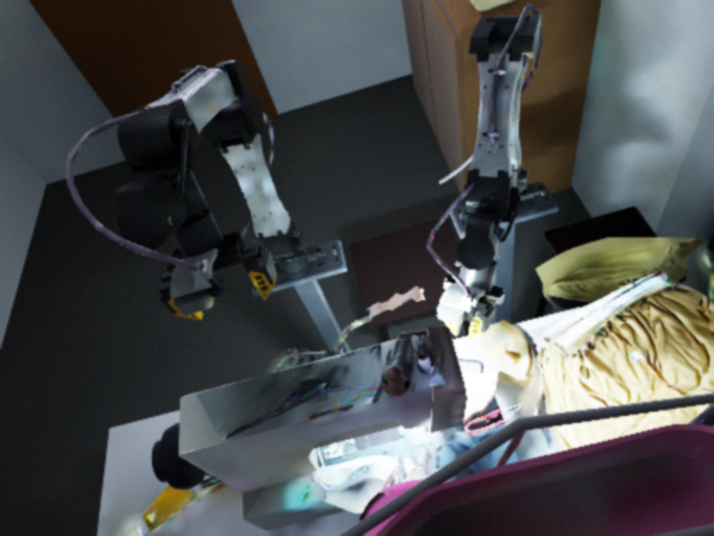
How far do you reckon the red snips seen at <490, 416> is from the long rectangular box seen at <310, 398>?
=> About 31.7 centimeters apart.
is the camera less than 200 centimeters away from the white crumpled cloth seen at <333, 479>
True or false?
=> True
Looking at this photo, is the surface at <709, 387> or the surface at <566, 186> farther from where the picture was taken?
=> The surface at <566, 186> lies farther out.
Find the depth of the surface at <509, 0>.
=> Roughly 150.8 centimeters from the viewpoint.
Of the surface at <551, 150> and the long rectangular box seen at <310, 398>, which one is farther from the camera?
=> The surface at <551, 150>, by depth.
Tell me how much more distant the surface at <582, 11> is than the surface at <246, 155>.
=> The gap is 65.3 centimeters.
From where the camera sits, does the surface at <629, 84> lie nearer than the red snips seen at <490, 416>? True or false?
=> False
